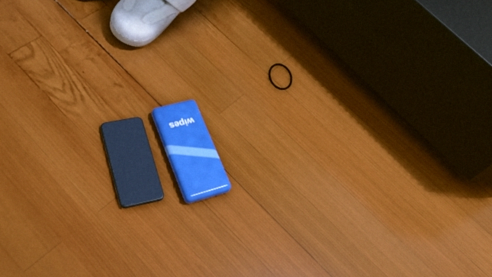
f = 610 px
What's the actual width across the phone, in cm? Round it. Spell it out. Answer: Seven centimetres
